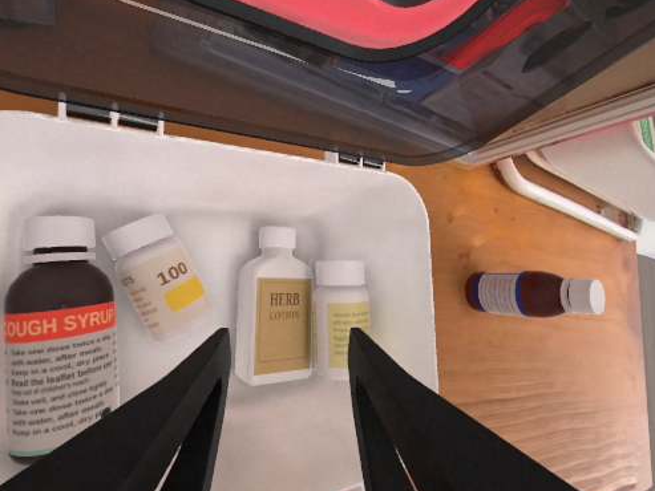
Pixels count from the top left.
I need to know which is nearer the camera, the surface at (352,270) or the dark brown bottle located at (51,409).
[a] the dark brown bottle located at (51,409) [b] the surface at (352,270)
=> a
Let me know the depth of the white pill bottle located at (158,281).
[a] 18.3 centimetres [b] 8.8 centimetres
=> a
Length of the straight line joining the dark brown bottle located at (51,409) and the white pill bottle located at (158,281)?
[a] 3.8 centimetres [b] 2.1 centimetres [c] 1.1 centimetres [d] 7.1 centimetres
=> d
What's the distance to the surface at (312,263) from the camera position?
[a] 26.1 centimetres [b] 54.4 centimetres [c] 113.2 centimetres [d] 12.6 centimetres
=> a
